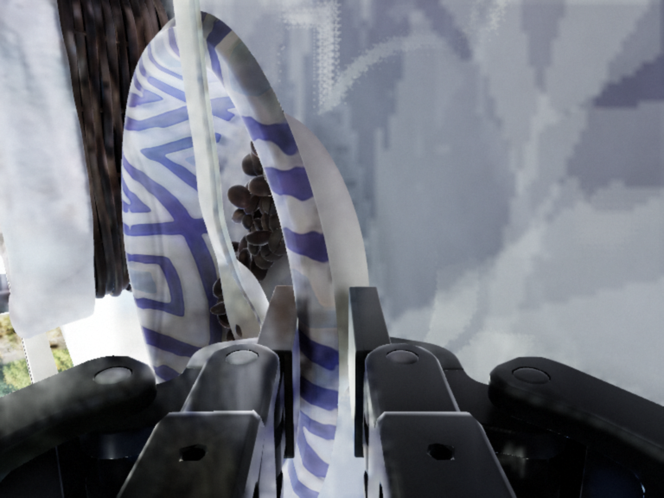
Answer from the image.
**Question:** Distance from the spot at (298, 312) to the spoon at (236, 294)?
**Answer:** Around 3.8 inches.

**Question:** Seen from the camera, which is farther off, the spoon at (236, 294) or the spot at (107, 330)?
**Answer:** The spot at (107, 330), by depth.

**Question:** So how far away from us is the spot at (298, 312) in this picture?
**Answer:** The depth is 4.2 inches.

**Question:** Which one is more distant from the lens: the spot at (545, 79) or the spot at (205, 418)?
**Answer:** That would be the spot at (545, 79).

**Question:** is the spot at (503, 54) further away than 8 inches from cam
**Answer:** no

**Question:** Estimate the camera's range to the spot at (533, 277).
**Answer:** Approximately 4.5 inches.

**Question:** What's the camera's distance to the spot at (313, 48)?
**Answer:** Roughly 6.6 inches.

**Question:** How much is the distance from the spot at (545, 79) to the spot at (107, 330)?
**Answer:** I get 22.2 inches.

